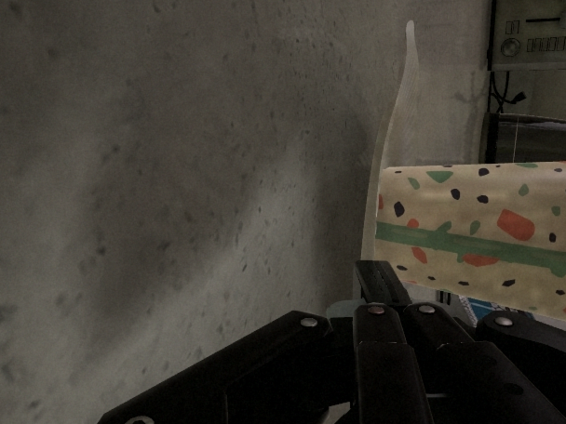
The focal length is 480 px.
1. What's the camera depth reading for the patterned paper cup at [435, 239]? No need to be exact. Answer in a sentence.
The distance from the camera to the patterned paper cup at [435, 239] is 0.23 m.
2. Along the viewing direction, how far away is the thin white curved strip at [397, 131]? No need to be exact. Answer in a sentence.
Measured from the camera, the thin white curved strip at [397, 131] is 0.31 m away.
3. Is pixel [207, 155] in front of pixel [279, 165], as seen from the camera?
yes
4. What's the range from the camera to pixel [434, 50]? No need to be exact. Answer in a sentence.
The depth of pixel [434, 50] is 0.46 m.
5. In this photo, does pixel [74, 67] lie less than 0.2 m from the point the shot was taken from?
yes
